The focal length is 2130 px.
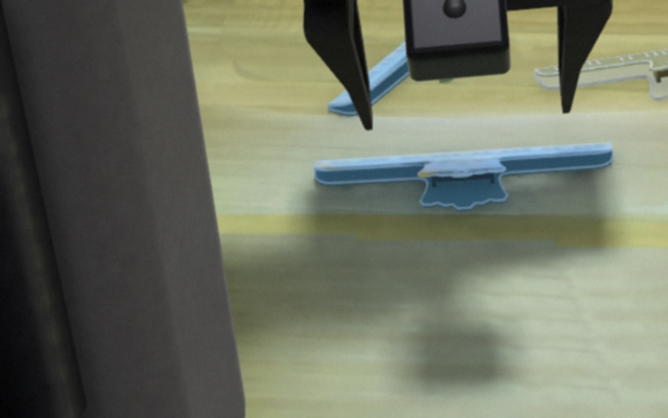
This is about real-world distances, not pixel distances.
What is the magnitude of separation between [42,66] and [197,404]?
5.84 inches

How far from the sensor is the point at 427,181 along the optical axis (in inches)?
40.57

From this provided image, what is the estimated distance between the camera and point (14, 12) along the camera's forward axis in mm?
582

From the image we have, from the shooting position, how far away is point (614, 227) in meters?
0.988

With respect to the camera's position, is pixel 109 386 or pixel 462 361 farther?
pixel 462 361

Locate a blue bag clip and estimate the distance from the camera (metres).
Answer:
[442,171], 1.007 metres

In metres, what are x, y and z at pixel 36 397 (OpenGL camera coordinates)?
(-0.090, -0.057, -0.641)

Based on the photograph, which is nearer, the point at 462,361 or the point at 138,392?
the point at 138,392

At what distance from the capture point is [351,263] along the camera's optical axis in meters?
0.985

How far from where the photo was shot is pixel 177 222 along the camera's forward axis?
0.664 m

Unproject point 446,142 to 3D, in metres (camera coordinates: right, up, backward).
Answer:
(0.056, 0.033, -1.061)

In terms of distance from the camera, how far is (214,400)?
71.1 centimetres

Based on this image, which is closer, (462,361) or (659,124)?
(462,361)

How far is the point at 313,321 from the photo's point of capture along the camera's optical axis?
952 millimetres

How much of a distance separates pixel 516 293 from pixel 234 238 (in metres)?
0.143

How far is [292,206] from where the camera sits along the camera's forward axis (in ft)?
3.374

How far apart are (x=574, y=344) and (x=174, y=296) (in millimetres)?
301

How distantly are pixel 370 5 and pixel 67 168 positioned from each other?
0.588 metres
